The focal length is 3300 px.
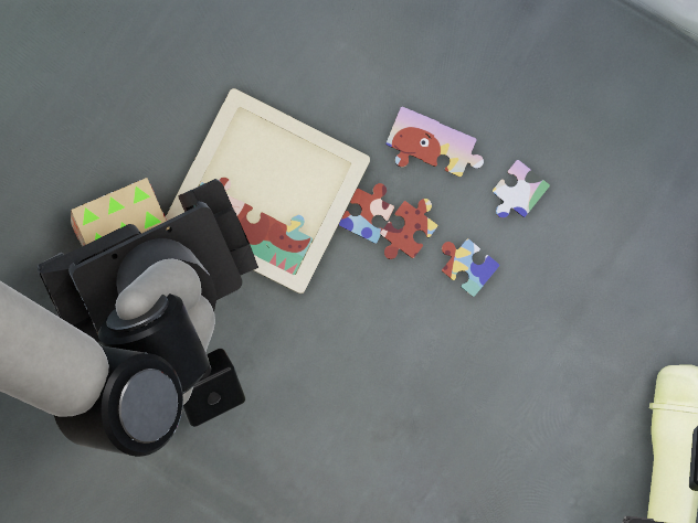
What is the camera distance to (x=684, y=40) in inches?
92.99

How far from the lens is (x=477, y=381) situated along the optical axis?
232.2cm

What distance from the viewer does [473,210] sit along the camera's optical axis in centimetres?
233.6

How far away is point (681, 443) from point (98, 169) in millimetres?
450

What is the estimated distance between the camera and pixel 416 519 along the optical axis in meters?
2.307

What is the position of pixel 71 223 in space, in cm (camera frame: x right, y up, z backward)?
(-19.4, 2.7, -231.2)

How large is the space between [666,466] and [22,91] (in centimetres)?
52.1

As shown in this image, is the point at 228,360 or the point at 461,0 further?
the point at 461,0

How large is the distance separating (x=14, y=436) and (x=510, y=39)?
0.450 meters

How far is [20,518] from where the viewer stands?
228.5 cm

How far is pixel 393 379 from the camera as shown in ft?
7.603

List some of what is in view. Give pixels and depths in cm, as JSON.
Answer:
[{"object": "wooden puzzle board", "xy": [277, 178], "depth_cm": 232.4}]

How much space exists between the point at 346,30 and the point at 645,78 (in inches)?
8.54

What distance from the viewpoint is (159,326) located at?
6.778 feet

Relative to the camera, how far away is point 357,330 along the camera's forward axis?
2319 mm

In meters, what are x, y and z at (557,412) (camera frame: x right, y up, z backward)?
(0.147, -0.106, -2.324)
